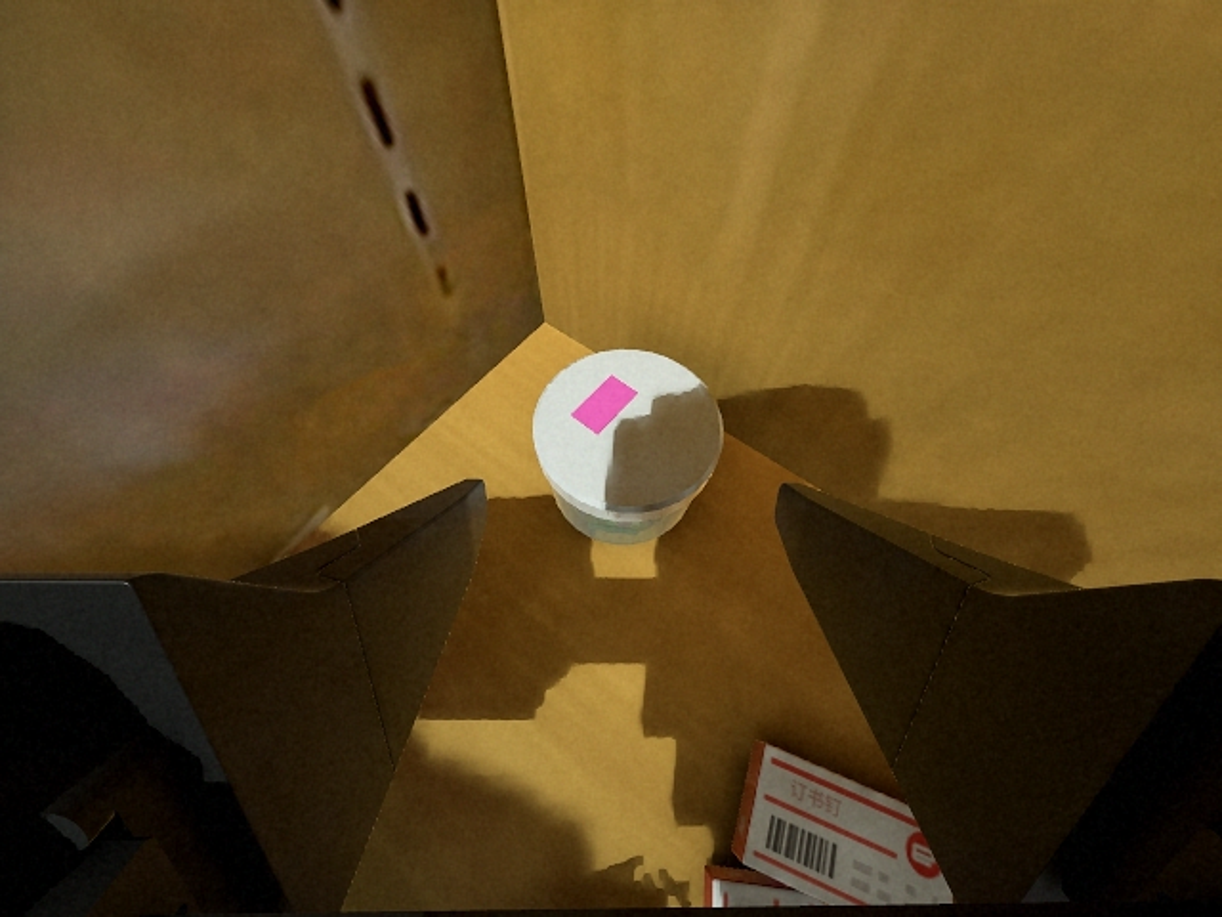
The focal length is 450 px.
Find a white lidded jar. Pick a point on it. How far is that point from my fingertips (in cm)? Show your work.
Where the fingertips would meet: at (632, 502), depth ≈ 11.0 cm
White lidded jar: at (610, 461), depth ≈ 13.1 cm
Forward = object depth - fingertip depth = 13.1 - 11.0 = 2.1 cm
Right of the fingertips ≈ -0.6 cm
Down from the fingertips ≈ -1.0 cm
Distance = √(forward² + right² + down²) = √(2.1² + (-0.6)² + (-1.0)²) = 2.4 cm
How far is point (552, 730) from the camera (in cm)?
13.6
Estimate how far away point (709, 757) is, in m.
0.13
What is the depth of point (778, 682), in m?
0.14
